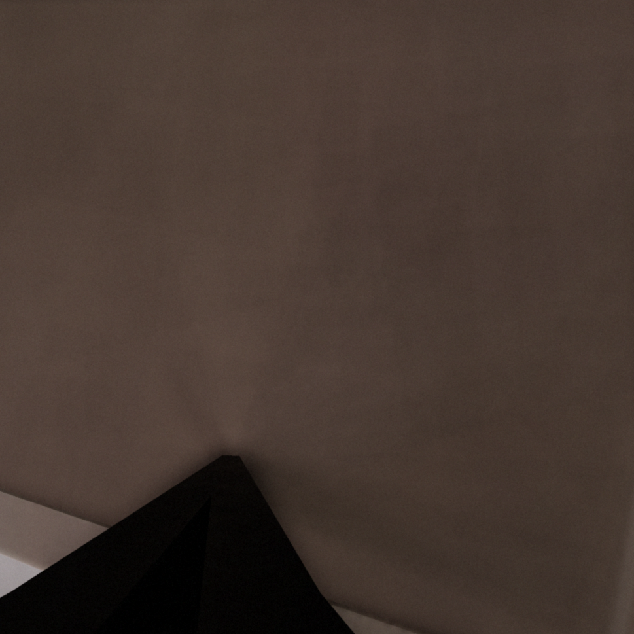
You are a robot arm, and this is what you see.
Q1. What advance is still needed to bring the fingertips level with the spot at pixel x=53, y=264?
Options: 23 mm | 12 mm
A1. 23 mm

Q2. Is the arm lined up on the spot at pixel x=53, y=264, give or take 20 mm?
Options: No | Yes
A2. No

